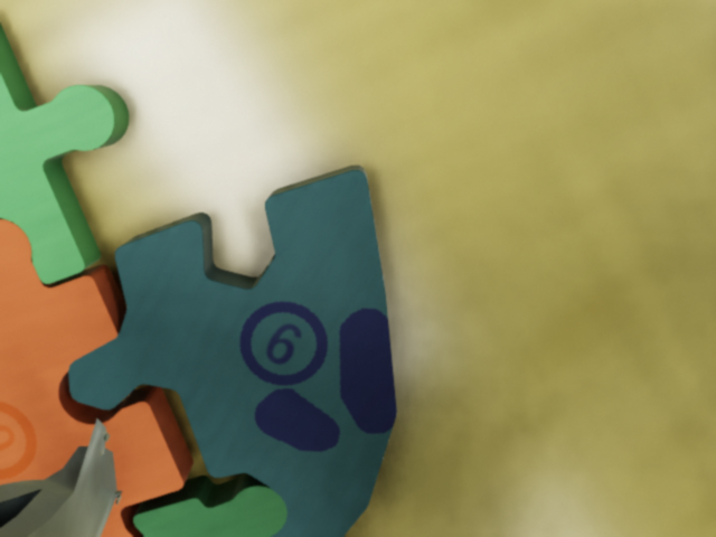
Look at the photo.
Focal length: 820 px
depth reading for the surface at column 376, row 248 - 9.4 cm.
the surface at column 328, row 242 ↔ the surface at column 232, row 505 distance - 3.5 cm.
estimated depth of the surface at column 421, row 128 - 9.7 cm.
distance from the surface at column 671, row 326 to the surface at column 92, row 8 - 7.9 cm.
the surface at column 92, row 8 camera distance - 9.4 cm.
the surface at column 328, row 242 distance to camera - 9.3 cm.
the surface at column 671, row 326 depth value - 10.2 cm.
